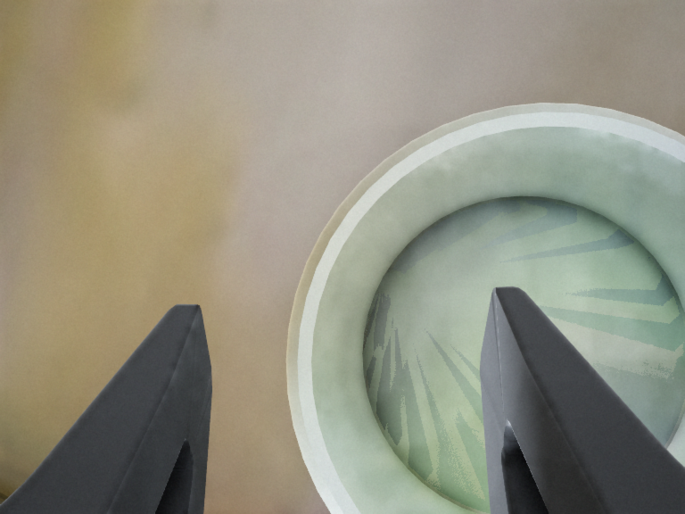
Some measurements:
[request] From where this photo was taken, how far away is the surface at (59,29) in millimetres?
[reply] 302 mm
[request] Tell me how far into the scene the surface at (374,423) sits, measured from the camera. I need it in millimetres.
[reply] 262 mm
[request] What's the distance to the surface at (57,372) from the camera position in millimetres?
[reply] 289 mm
